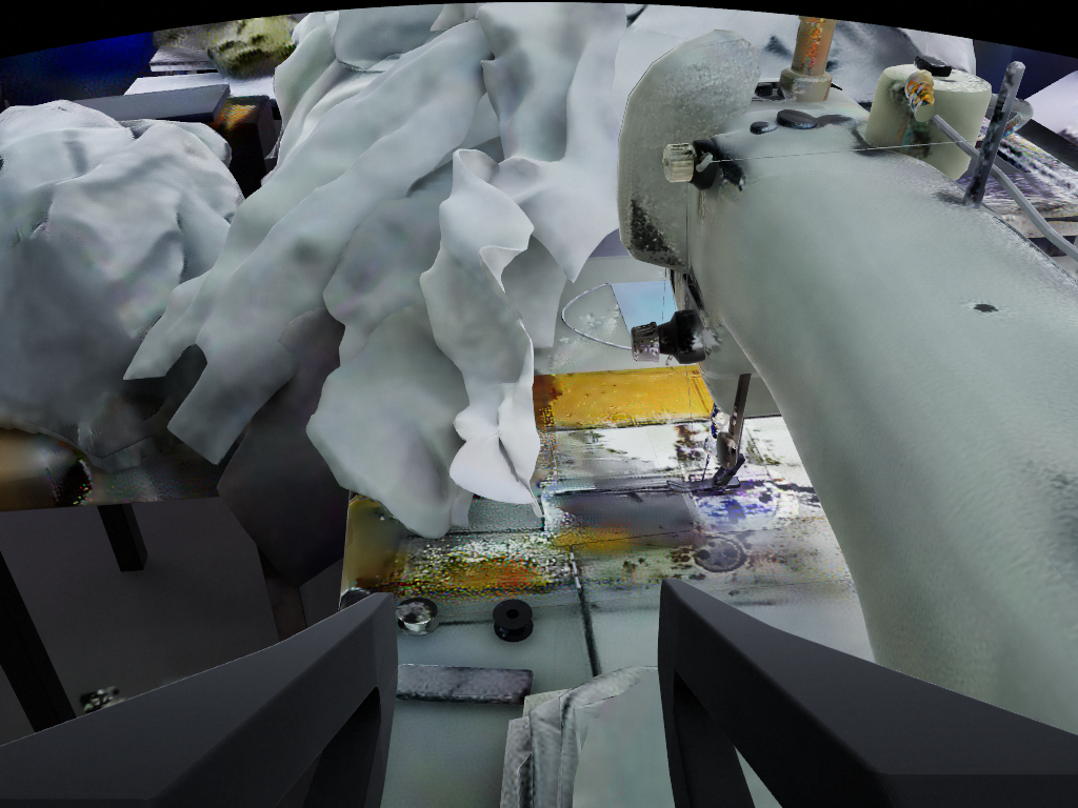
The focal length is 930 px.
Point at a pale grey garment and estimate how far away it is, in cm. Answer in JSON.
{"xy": [417, 413], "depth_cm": 51.2}
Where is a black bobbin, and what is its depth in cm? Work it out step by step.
Pixel: (512, 615)
Opposite edges: (511, 599), (514, 641)
Span in pixels = sqrt((514 - 511)^2 + (641 - 599)^2) = 42 px
True span ≈ 1.9 cm
Distance = focal length * true span / span in pixels = 930 * 1.9 / 42 = 42.1 cm
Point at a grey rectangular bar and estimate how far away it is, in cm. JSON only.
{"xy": [426, 678], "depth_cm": 39.4}
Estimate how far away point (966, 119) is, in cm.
31.3
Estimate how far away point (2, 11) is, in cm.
1.6
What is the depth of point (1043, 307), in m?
0.241
